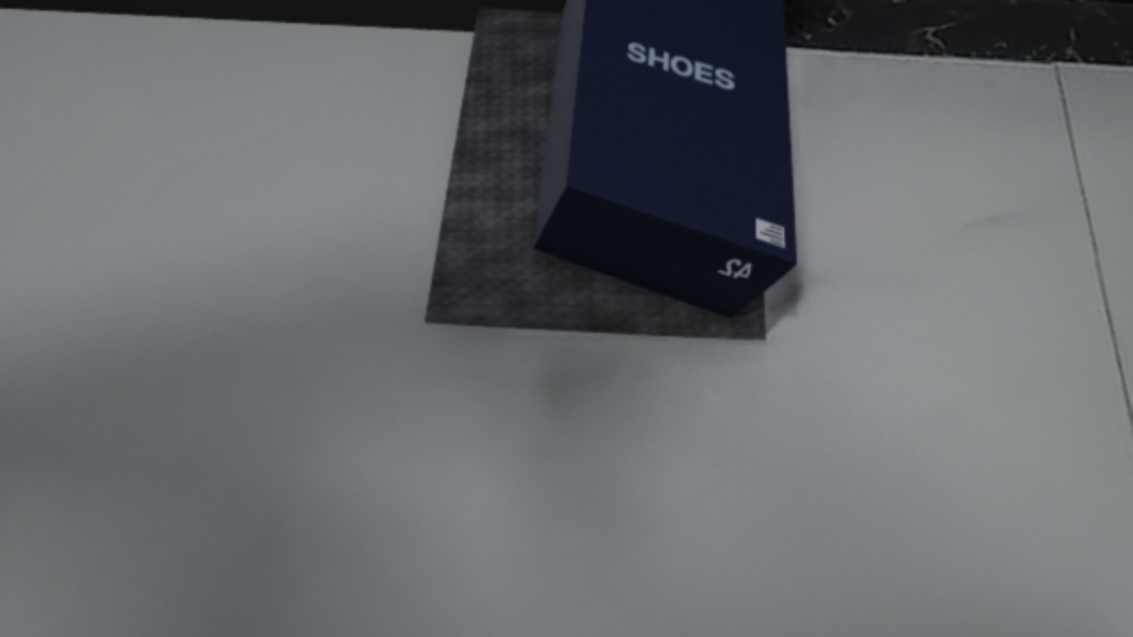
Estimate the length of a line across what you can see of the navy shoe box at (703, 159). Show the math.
Physical size ≈ 22.0 cm
Opposite edges: (543, 159), (791, 159)
Size in the image = 791 - 543 = 248 px
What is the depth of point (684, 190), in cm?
67.9
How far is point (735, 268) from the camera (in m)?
0.678
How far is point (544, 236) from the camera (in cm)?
75.7
